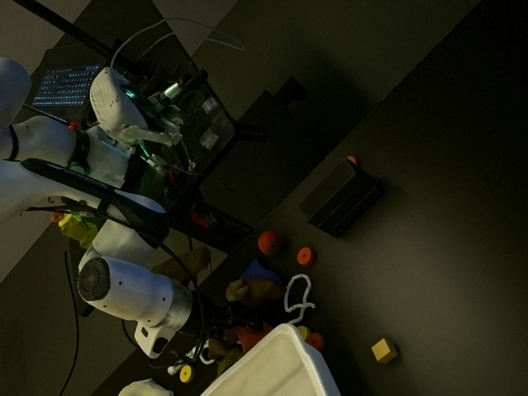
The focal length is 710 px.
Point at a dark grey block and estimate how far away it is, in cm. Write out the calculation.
Pixel: (350, 181)
Edge pixels: (304, 218), (357, 166)
Apparent size = √((357 − 304)² + (218 − 166)²) = 74 px
True size ≈ 13.2 cm
Distance from the camera = focal length × true size ÷ apparent size = 710 × 13.2 ÷ 74 = 126.6 cm
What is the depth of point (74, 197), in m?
1.14
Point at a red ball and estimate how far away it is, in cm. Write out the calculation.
Pixel: (266, 245)
Edge pixels: (265, 232), (275, 253)
Apparent size = √((275 − 265)² + (253 − 232)²) = 23 px
True size ≈ 4.7 cm
Distance from the camera = focal length × true size ÷ apparent size = 710 × 4.7 ÷ 23 = 145.1 cm
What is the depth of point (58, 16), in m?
1.74
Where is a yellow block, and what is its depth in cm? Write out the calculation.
Pixel: (384, 353)
Edge pixels: (378, 342), (391, 359)
Apparent size = √((391 − 378)² + (359 − 342)²) = 21 px
True size ≈ 3.4 cm
Distance from the camera = focal length × true size ÷ apparent size = 710 × 3.4 ÷ 21 = 115.0 cm
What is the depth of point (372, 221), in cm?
128.9
